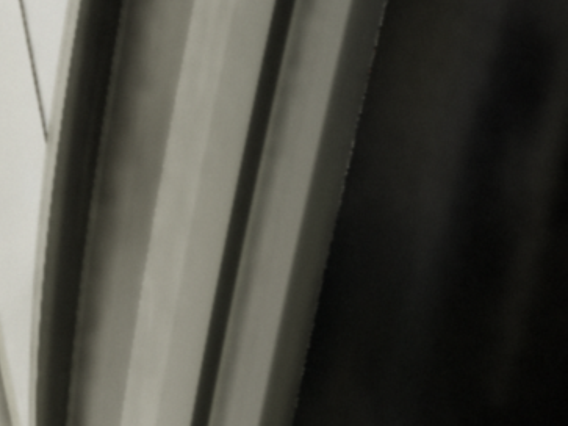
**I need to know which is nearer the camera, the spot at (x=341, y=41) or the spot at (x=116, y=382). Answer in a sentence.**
The spot at (x=341, y=41) sits closer.

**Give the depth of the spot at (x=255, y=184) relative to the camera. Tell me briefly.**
13.1 cm from the camera.

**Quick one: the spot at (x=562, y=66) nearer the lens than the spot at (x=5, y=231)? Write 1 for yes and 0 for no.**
1

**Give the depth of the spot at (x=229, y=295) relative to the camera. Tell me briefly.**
Approximately 13.4 cm.

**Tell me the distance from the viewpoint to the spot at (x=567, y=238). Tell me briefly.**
Somewhere near 13.5 cm.

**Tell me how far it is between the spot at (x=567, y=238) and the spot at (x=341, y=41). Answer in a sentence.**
I'd say 4.3 cm.

